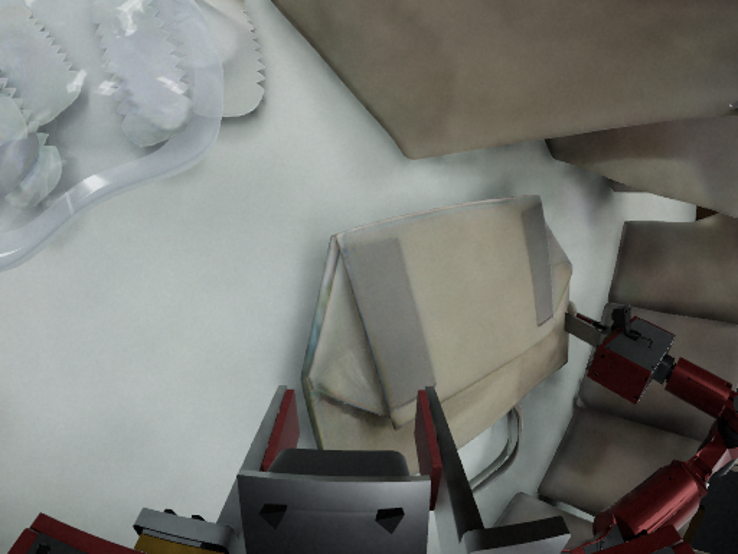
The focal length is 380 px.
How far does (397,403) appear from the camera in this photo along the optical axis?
0.898 feet

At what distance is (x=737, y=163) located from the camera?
0.818ft

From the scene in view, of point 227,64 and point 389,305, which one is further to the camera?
point 389,305

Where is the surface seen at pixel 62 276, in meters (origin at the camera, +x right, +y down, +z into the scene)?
(-0.193, 0.000, 0.181)

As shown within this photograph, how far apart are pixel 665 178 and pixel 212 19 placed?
0.48m

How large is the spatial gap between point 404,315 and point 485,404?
182mm

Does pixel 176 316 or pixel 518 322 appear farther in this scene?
pixel 518 322

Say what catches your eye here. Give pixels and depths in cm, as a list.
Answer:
- folded beige tote (479, 322): 33.6 cm

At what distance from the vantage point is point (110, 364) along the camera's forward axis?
20.3cm

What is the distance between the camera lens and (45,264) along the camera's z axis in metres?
0.17

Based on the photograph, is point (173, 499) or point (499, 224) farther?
point (499, 224)

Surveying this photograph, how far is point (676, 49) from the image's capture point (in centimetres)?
11.0

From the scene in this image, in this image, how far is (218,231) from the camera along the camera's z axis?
24.0 centimetres

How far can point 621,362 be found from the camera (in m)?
0.35

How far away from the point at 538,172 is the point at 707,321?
42.8cm

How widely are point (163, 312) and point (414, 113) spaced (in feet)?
0.75

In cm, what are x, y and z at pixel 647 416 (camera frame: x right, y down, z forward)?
(46.4, 23.1, 47.4)

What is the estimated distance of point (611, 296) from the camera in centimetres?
63.7
